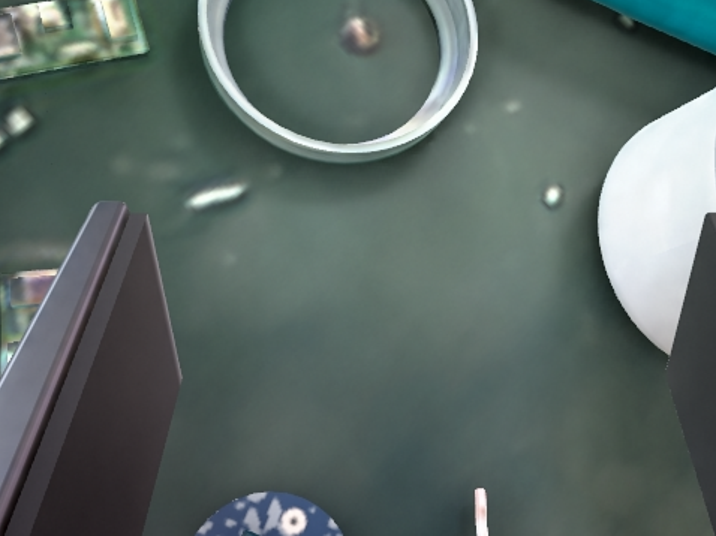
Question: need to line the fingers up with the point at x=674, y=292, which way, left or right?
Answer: Right.

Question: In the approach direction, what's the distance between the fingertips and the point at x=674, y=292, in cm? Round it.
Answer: 4 centimetres.

